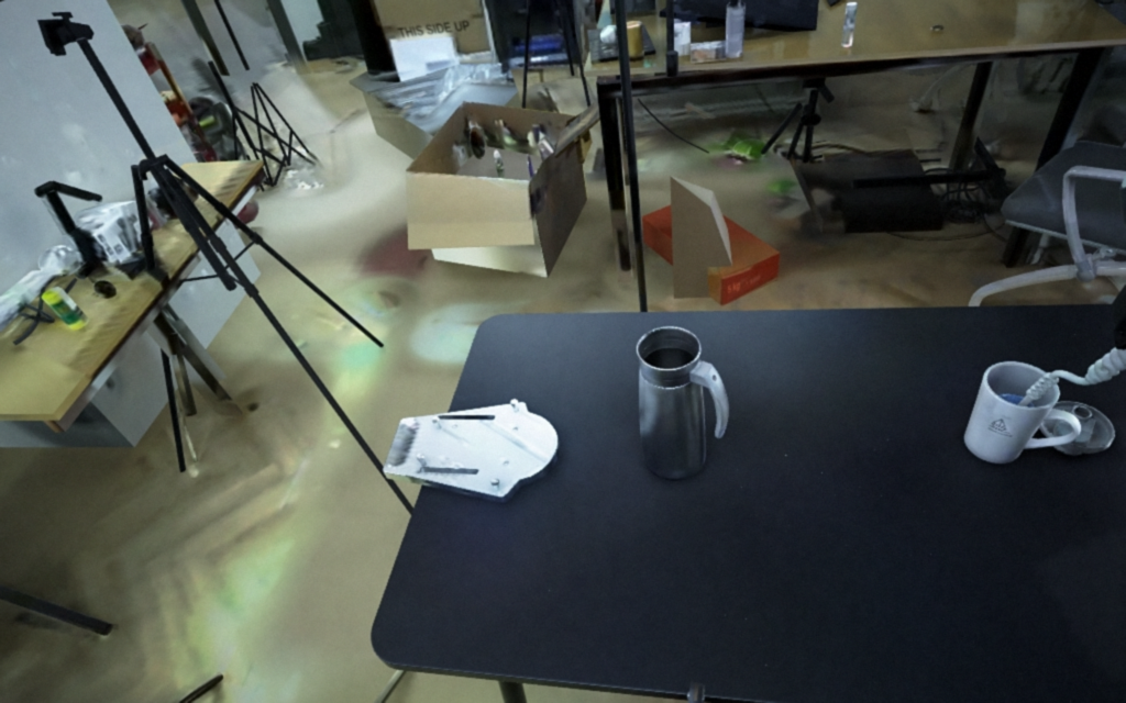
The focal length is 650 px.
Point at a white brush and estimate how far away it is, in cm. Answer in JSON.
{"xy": [1114, 366], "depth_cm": 68.5}
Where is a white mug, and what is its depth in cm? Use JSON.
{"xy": [985, 432], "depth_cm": 89.6}
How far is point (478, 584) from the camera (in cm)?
89.9
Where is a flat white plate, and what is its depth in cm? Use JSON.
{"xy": [466, 453], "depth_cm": 104.5}
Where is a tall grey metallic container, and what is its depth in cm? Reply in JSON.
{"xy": [679, 420], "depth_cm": 88.7}
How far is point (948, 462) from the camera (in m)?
0.932
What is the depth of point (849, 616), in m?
0.798
